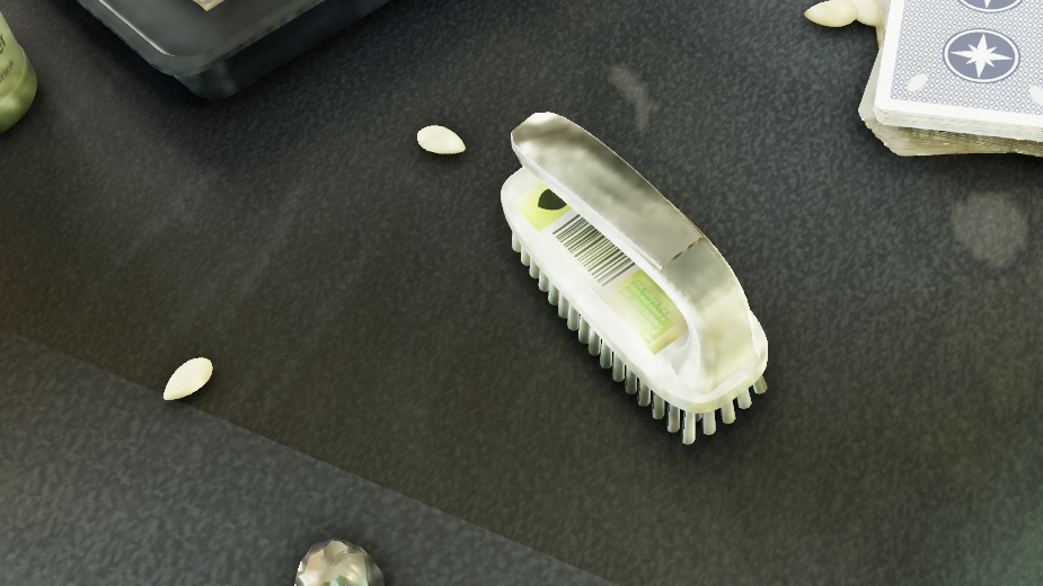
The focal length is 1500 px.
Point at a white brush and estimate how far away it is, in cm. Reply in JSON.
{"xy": [698, 313], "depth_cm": 40.6}
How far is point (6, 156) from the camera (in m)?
0.555
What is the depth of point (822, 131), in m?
0.511
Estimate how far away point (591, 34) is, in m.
0.551
